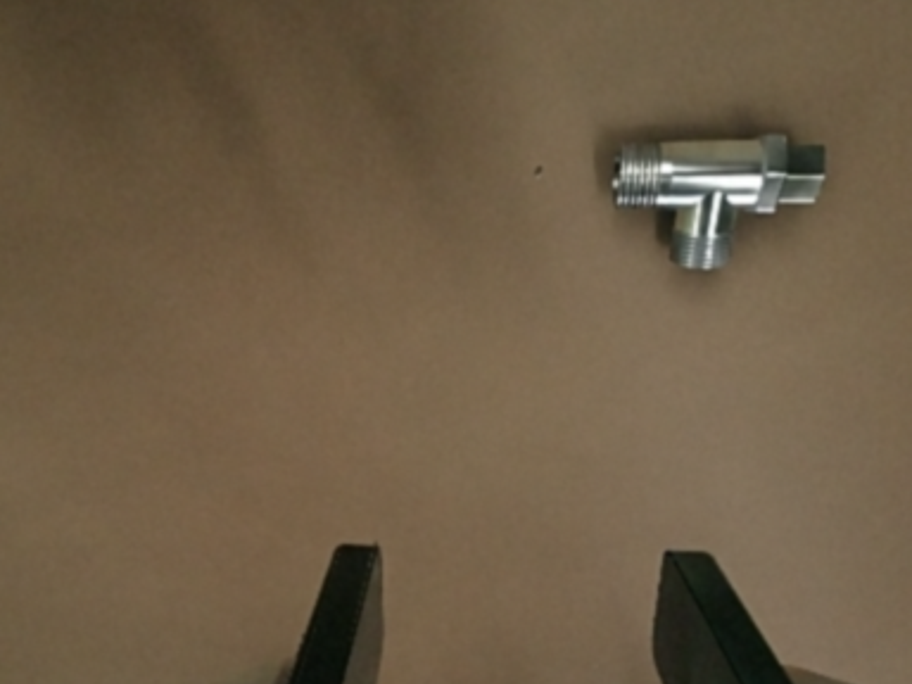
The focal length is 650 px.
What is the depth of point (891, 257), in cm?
21.6
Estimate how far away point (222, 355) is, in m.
0.246
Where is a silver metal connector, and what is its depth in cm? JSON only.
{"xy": [711, 193], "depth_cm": 19.2}
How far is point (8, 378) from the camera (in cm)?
25.6
